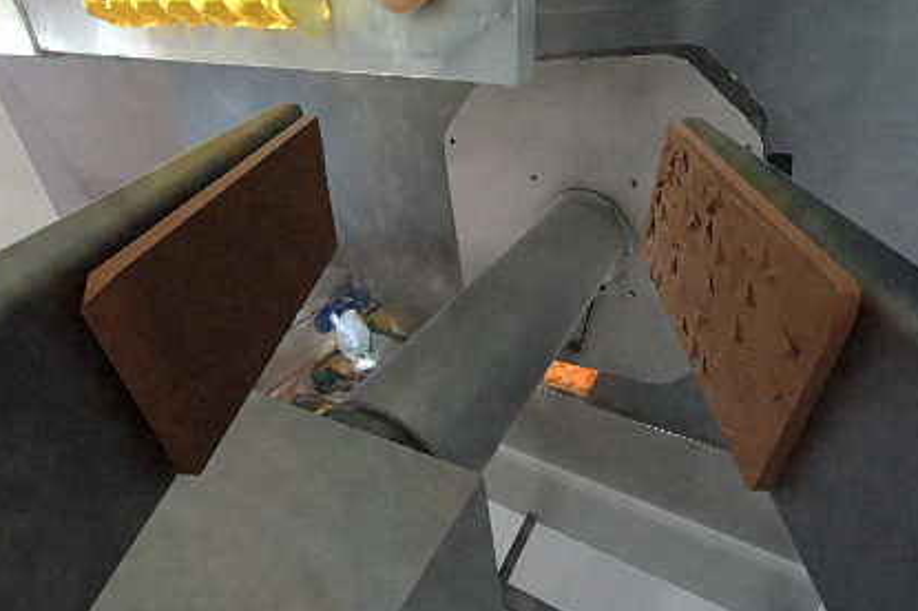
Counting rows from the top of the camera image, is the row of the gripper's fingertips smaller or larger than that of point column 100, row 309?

Smaller.

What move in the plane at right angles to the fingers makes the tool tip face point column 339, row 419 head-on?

143 mm to the left, then 308 mm down.

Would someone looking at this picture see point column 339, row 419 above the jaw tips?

No.

